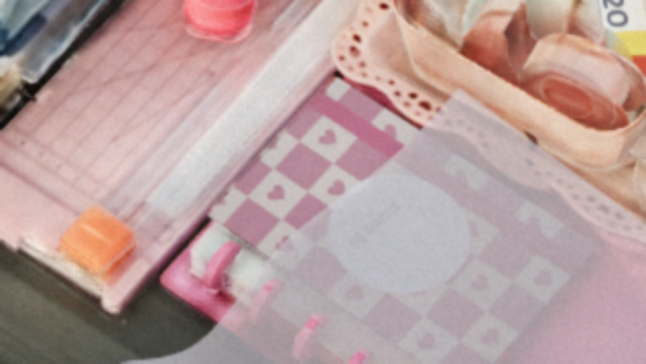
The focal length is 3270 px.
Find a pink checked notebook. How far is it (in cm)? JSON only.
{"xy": [340, 133], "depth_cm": 143.2}
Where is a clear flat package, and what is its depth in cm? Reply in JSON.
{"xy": [53, 41], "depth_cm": 142.4}
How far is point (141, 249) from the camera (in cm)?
140.0
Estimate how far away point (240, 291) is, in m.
1.386
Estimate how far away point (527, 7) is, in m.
1.458
